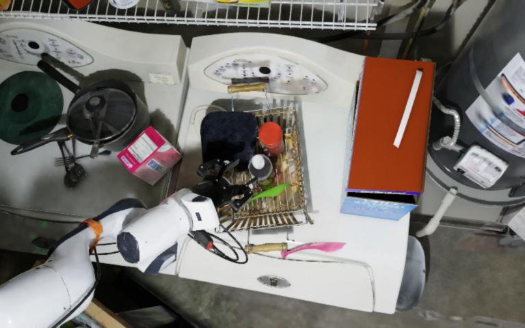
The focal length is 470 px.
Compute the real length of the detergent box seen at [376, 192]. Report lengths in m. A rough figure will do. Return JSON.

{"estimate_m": 0.4}

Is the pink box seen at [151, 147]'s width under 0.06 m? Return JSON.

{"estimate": false}

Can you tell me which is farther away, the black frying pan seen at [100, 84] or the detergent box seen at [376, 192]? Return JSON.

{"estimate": "black frying pan"}

